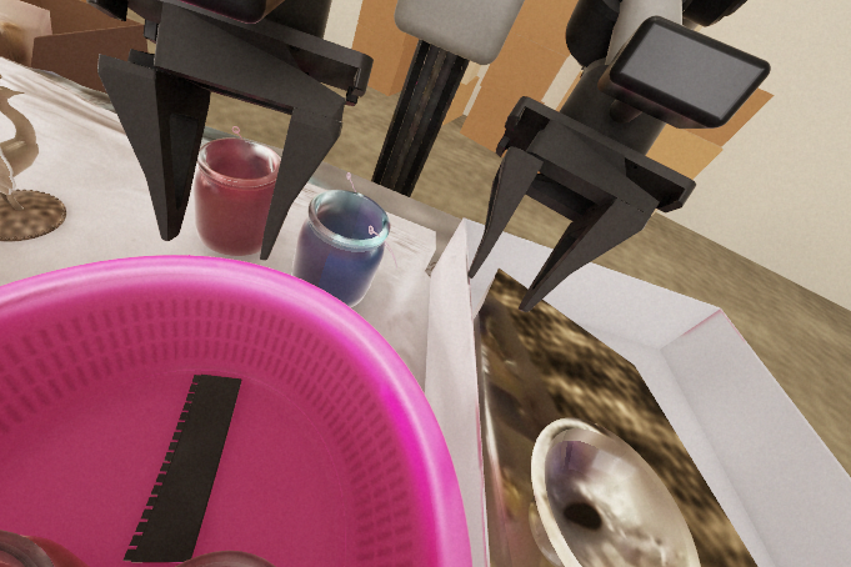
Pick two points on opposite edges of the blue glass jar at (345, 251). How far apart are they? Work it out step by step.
True size ≈ 9.1 cm
Opposite edges: (307, 210), (372, 279)
Apparent size = √((372 − 307)² + (279 − 210)²) = 95 px
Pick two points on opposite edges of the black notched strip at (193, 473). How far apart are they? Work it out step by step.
True size ≈ 3.5 cm
Opposite edges: (162, 462), (213, 481)
Apparent size = √((213 − 162)² + (481 − 462)²) = 54 px
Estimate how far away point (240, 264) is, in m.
0.259
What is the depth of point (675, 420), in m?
0.397
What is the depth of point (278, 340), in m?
0.273
